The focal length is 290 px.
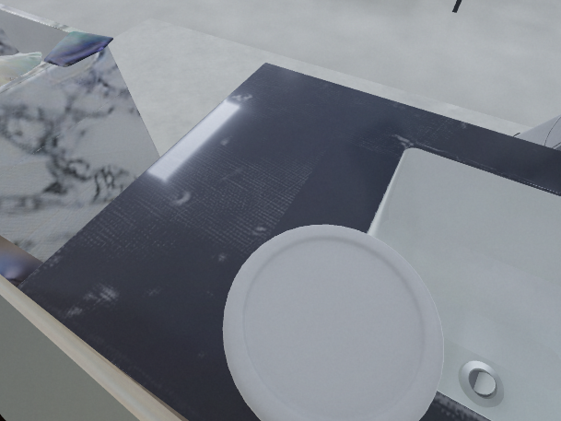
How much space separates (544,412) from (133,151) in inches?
40.94

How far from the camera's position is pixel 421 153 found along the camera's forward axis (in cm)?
42.5

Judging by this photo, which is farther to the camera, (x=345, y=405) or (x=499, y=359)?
(x=499, y=359)

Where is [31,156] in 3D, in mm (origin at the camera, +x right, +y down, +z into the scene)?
(-549, -119, 650)

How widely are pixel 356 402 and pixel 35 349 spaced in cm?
6.5

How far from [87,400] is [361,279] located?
72mm

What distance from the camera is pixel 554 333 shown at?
427 mm

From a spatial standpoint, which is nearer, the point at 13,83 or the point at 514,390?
the point at 514,390

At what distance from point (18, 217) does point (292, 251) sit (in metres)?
0.84

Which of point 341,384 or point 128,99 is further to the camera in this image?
point 128,99

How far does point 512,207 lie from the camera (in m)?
0.41

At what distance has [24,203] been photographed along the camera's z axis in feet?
2.21

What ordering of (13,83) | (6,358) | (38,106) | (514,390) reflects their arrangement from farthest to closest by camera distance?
(38,106)
(13,83)
(514,390)
(6,358)

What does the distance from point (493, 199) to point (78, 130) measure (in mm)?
874

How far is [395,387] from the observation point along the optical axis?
0.222ft

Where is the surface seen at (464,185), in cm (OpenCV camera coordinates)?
(27.2, -3.6, 42.7)

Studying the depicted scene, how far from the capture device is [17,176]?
640mm

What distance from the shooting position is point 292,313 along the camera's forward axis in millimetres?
78

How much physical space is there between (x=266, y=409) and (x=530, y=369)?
1.702 ft

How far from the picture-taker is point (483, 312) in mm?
446

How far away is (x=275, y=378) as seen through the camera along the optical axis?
6.9 centimetres

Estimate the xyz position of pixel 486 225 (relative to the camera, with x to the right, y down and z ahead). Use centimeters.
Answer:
(32.4, 2.4, 45.4)

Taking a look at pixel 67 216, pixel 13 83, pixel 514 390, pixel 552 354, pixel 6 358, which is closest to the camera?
pixel 6 358
